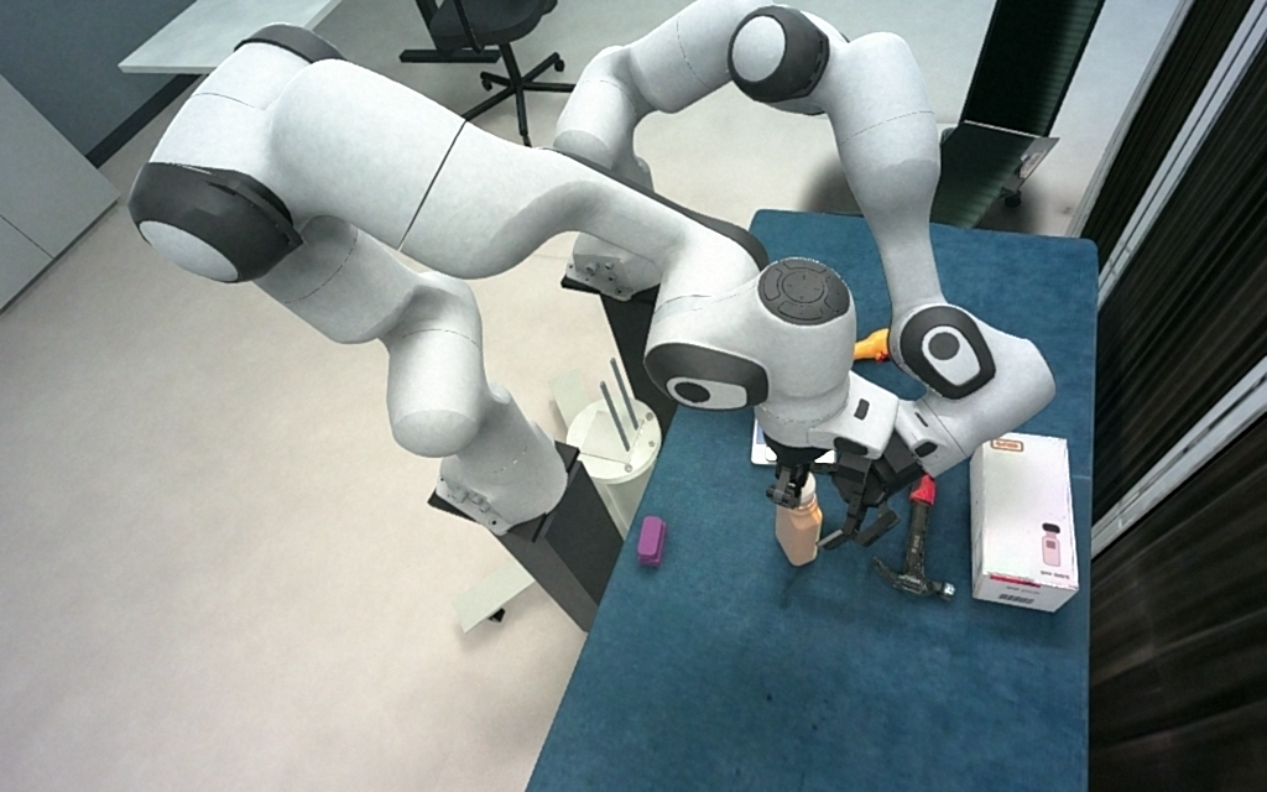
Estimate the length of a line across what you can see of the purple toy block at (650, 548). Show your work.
Actual size ≈ 7.0 cm
Endpoints: (647, 565), (656, 517)
Apparent size = √((656 − 647)² + (565 − 517)²) = 49 px
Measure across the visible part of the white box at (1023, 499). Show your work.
Actual size ≈ 22.1 cm
Endpoints: (1022, 434), (1026, 607)
Apparent size = √((1026 − 1022)² + (607 − 434)²) = 173 px
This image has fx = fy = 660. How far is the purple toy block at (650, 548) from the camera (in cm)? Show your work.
Depth = focal length × actual size ÷ apparent size = 660 × 7.0 ÷ 49 = 94.3 cm
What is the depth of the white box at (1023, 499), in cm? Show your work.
Depth = focal length × actual size ÷ apparent size = 660 × 22.1 ÷ 173 = 84.3 cm
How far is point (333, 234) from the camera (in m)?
0.618
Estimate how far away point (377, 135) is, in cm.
43.8
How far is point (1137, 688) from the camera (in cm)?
94.2
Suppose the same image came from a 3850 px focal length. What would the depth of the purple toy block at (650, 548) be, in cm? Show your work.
Depth = focal length × actual size ÷ apparent size = 3850 × 7.0 ÷ 49 = 550.0 cm
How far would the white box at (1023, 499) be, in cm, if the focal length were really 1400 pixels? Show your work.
Depth = focal length × actual size ÷ apparent size = 1400 × 22.1 ÷ 173 = 178.8 cm
